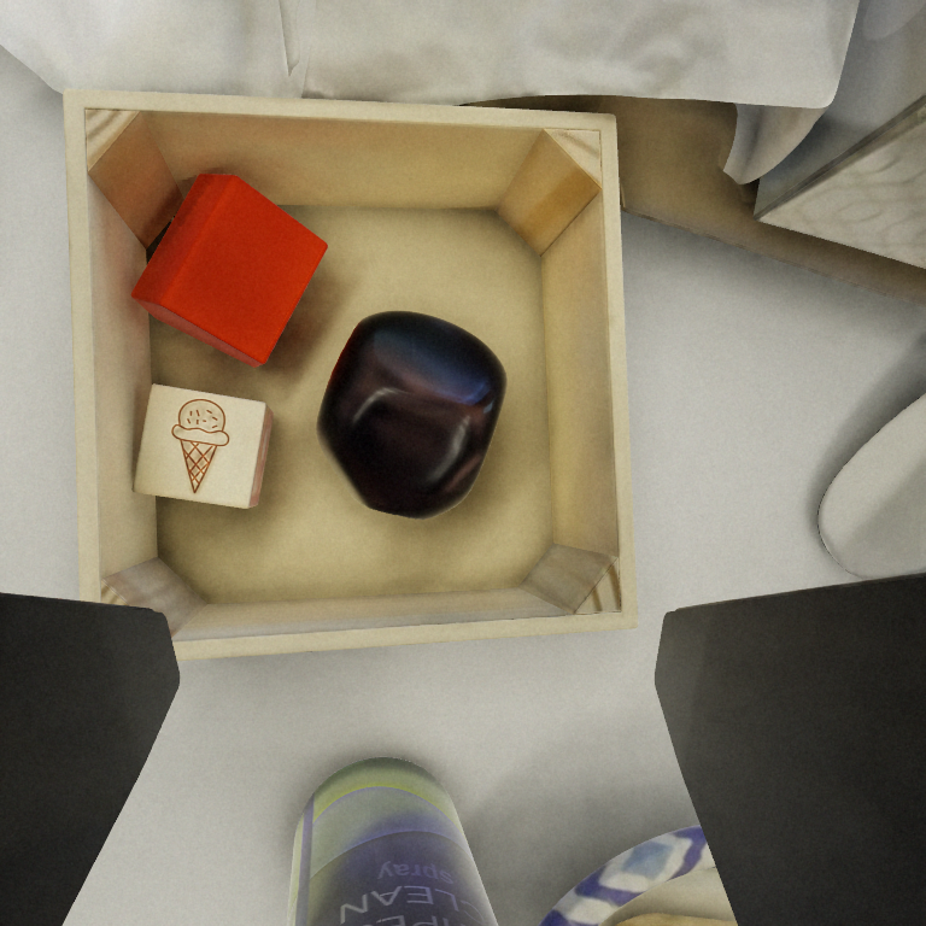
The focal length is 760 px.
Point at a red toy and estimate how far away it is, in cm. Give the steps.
Position in the image: (220, 277)
Edge pixels: (193, 337), (268, 199)
Size in pixels = √((268 − 193)² + (337 − 199)²) = 157 px
True size ≈ 4.5 cm
Depth = focal length × true size ÷ size in pixels = 760 × 4.5 ÷ 157 = 21.8 cm
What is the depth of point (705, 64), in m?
0.172
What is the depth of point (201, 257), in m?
0.196
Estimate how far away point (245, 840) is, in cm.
23.2
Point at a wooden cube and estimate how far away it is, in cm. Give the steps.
Position in the image: (197, 450)
Edge pixels: (142, 437), (266, 458)
Size in pixels = √((266 − 142)² + (458 − 437)²) = 126 px
True size ≈ 3.4 cm
Depth = focal length × true size ÷ size in pixels = 760 × 3.4 ÷ 126 = 20.5 cm
